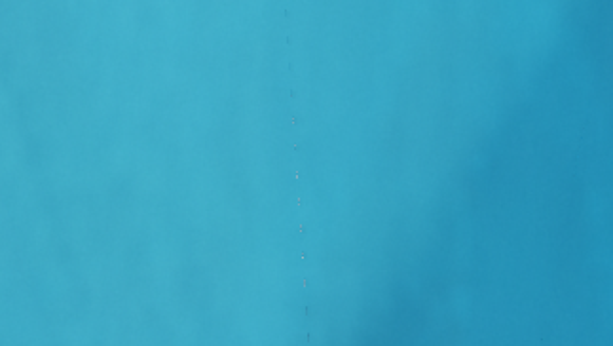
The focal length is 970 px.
The z-distance from the camera to the surface at column 500, row 50 is 2.9 in.
distance from the surface at column 4, row 168 to the surface at column 148, row 293 is roughly 0.8 in
Relative to the camera, the surface at column 606, row 259 sits at a depth of 3.0 in.
Measured in 3D, the distance from the surface at column 414, row 326 to the surface at column 25, row 168 is 1.6 in.
The surface at column 25, row 168 has a depth from the camera of 2.9 in.
The surface at column 69, row 183 is at a depth of 3.0 in.
Seen from the camera, the surface at column 414, row 326 lies at a depth of 3.6 in.
